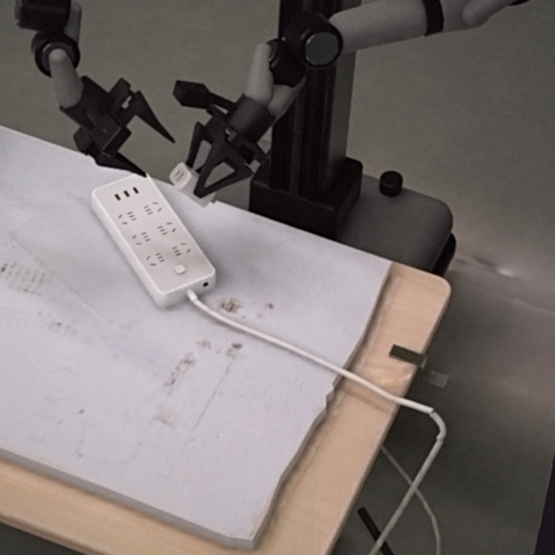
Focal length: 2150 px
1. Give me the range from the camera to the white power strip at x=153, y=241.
~2.92 m
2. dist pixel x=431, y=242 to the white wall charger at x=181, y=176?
~0.89 m
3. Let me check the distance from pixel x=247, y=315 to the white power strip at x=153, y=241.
~0.17 m
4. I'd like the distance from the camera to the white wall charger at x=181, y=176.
~2.83 m
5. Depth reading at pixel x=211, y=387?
~2.80 m
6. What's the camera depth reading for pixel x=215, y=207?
~3.01 m
